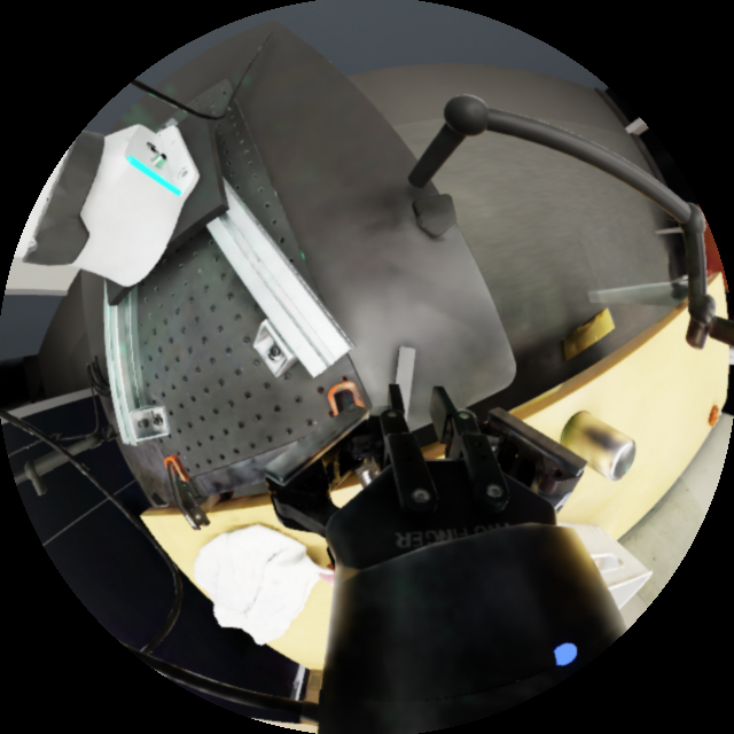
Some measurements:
[request] Tell me how far it is between the surface at x=618, y=403 and the yellow rectangle at x=591, y=332. (Unit: centimeters) Round it. Format: JSON
[reply] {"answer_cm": 100}
[request] Please give distance of the steel cup at x=588, y=430 from the white towel at x=278, y=587. (Unit: centimeters) Round it. Format: JSON
[reply] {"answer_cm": 52}
[request] How much more distant from the viewpoint is the yellow rectangle at x=591, y=332 than the white towel at x=278, y=587? (Unit: centimeters) Round it. Format: JSON
[reply] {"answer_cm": 59}
[request] Taking the surface at x=215, y=262 as the closer one, how much farther is the surface at x=591, y=283? (Unit: centimeters) Round it. Format: JSON
[reply] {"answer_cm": 65}
[request] What's the distance to the surface at x=555, y=288 from the camera position? (Unit: centimeters) Round it. Format: JSON
[reply] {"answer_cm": 90}
[request] is the camera less than 40 centimeters away from the steel cup at x=588, y=430
Format: JSON
[reply] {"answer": true}
